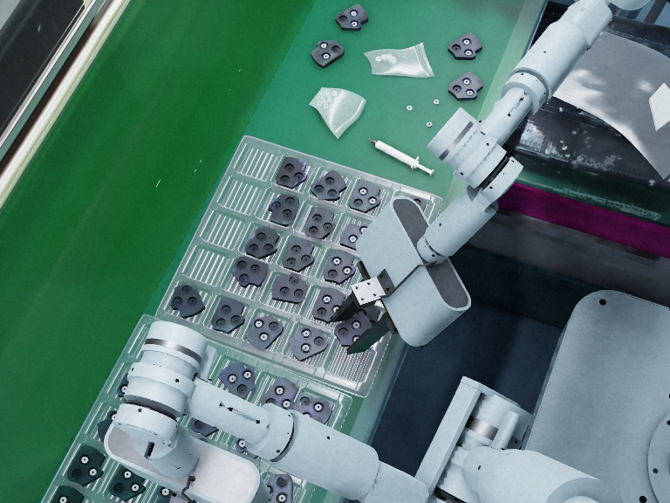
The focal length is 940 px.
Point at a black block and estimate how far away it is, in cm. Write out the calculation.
Pixel: (181, 296)
Endpoints: (172, 307), (199, 294)
Size in the image = √((199 - 172)² + (307 - 294)²) = 30 px
Physical size ≈ 4.0 cm
Depth = focal length × physical size / size in the image = 940 × 4.0 / 30 = 125.3 cm
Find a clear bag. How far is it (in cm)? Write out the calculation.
Pixel: (393, 58)
Endpoints: (371, 68), (427, 59)
Size in the image = √((427 - 371)² + (68 - 59)²) = 57 px
Physical size ≈ 8.4 cm
Depth = focal length × physical size / size in the image = 940 × 8.4 / 57 = 138.5 cm
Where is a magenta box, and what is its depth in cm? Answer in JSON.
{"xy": [523, 196], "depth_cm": 156.9}
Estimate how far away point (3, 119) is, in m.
1.316
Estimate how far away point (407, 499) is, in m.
0.893
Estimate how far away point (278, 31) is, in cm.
145.1
